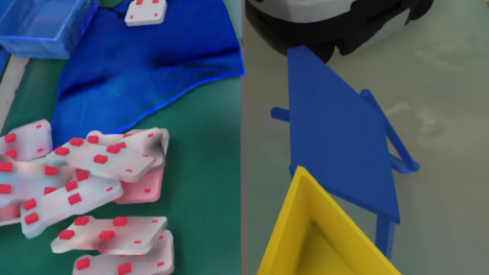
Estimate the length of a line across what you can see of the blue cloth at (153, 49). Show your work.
True size: about 32.5 cm
Edges: (57, 92), (229, 17)
Size in pixels = sqrt((229 - 57)^2 + (92 - 17)^2) = 188 px
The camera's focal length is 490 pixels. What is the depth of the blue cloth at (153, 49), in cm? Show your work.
Distance from the camera = focal length * true size / size in pixels = 490 * 32.5 / 188 = 84.7 cm
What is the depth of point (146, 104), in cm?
78.9
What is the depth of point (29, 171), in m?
0.651
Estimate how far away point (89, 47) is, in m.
0.888
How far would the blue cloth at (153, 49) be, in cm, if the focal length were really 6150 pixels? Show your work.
Distance from the camera = focal length * true size / size in pixels = 6150 * 32.5 / 188 = 1063.2 cm
